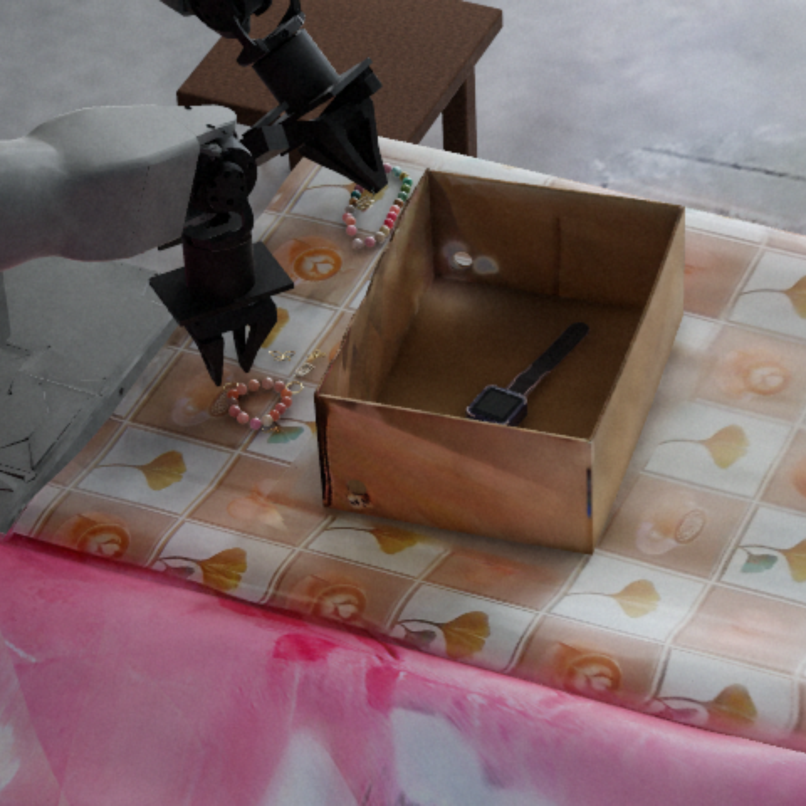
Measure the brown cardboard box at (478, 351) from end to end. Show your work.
Physical span ≈ 26.3 cm
Edge pixels: (346, 327), (657, 384)
Span in pixels = √((657 − 346)² + (384 − 327)²) = 316 px
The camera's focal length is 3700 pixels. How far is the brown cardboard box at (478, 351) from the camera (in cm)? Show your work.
Distance from the camera = focal length × physical span / span in pixels = 3700 × 26.3 / 316 = 307.9 cm
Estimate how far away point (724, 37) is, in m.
4.307
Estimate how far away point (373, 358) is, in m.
3.058
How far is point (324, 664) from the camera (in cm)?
278.4
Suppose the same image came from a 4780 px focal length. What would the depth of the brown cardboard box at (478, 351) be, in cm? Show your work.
Distance from the camera = focal length × physical span / span in pixels = 4780 × 26.3 / 316 = 397.8 cm
